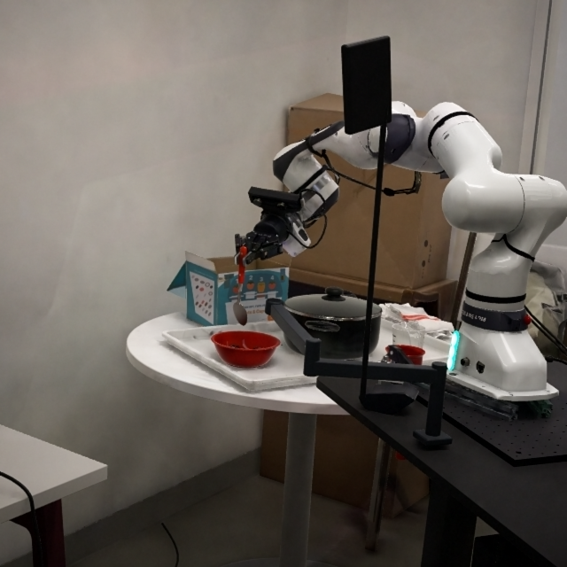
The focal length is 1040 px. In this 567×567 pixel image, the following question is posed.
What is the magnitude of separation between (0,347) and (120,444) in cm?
59.9

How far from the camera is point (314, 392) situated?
227.8 centimetres

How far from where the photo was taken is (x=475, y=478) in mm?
1629

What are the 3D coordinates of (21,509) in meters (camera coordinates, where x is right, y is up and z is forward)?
(-0.420, -0.364, 1.668)

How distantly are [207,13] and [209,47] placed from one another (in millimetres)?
99

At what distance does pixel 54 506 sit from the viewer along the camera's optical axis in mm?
1883

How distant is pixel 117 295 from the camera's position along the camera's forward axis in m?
2.974

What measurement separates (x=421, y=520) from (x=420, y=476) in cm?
17.9

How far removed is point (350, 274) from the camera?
3463mm

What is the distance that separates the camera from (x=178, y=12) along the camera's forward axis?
2.987 m

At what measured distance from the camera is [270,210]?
2484mm

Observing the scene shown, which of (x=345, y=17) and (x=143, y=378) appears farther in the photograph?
(x=345, y=17)

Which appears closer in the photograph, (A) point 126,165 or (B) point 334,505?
(A) point 126,165

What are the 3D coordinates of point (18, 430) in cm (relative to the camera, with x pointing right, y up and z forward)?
(-70.0, -38.7, 274.1)

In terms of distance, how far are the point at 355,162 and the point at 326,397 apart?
529mm

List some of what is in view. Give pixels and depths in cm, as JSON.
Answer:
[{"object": "glass pot lid", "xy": [307, 306], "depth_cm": 253.2}, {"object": "red-handled spoon", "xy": [239, 309], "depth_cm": 240.7}, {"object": "red bowl", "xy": [242, 340], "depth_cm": 251.1}]

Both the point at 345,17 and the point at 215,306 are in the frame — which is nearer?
the point at 215,306

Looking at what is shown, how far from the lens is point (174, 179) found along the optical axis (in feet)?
10.155
